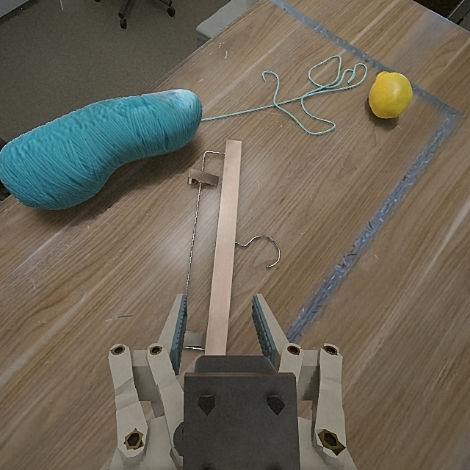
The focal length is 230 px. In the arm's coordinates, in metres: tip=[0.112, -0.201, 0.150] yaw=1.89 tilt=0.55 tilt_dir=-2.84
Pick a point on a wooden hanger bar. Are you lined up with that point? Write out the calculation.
Wooden hanger bar: at (217, 314)
Where the gripper would land: (214, 300)
Offset right in the image ≈ 0.005 m
Offset up in the image ≈ -0.019 m
Image right, in the arm's axes = (cos(yaw), sin(yaw)) = (cos(1.89), sin(1.89)) = (-0.314, 0.949)
Image up, in the arm's axes = (-sin(yaw), cos(yaw)) = (-0.949, -0.314)
Move = offset right * image right + offset up * image up = 0.005 * (-0.314, 0.949) + (-0.019) * (-0.949, -0.314) = (0.016, 0.011) m
Goal = tip + move = (0.112, -0.201) + (0.016, 0.011) = (0.128, -0.190) m
Length of the move = sqrt(0.016^2 + 0.011^2) = 0.019 m
Lined up (within 0.02 m)? 0.019 < 0.02, so yes
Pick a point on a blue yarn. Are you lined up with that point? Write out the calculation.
Blue yarn: at (43, 158)
Where the gripper would land: (214, 300)
Offset right in the image ≈ -0.207 m
Offset up in the image ≈ 0.167 m
Image right, in the arm's axes = (cos(yaw), sin(yaw)) = (cos(1.89), sin(1.89)) = (-0.314, 0.949)
Image up, in the arm's axes = (-sin(yaw), cos(yaw)) = (-0.949, -0.314)
Move = offset right * image right + offset up * image up = -0.207 * (-0.314, 0.949) + 0.167 * (-0.949, -0.314) = (-0.093, -0.249) m
Goal = tip + move = (0.112, -0.201) + (-0.093, -0.249) = (0.019, -0.450) m
Length of the move = sqrt((-0.093)^2 + (-0.249)^2) = 0.266 m
Lined up (within 0.02 m)? 0.266 >= 0.02, so no
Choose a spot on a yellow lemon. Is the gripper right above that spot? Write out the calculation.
Yellow lemon: at (393, 102)
Where the gripper would land: (214, 300)
Offset right in the image ≈ 0.298 m
Offset up in the image ≈ 0.313 m
Image right, in the arm's axes = (cos(yaw), sin(yaw)) = (cos(1.89), sin(1.89)) = (-0.314, 0.949)
Image up, in the arm's axes = (-sin(yaw), cos(yaw)) = (-0.949, -0.314)
Move = offset right * image right + offset up * image up = 0.298 * (-0.314, 0.949) + 0.313 * (-0.949, -0.314) = (-0.391, 0.185) m
Goal = tip + move = (0.112, -0.201) + (-0.391, 0.185) = (-0.279, -0.016) m
Length of the move = sqrt((-0.391)^2 + 0.185^2) = 0.433 m
Lined up (within 0.02 m)? 0.433 >= 0.02, so no
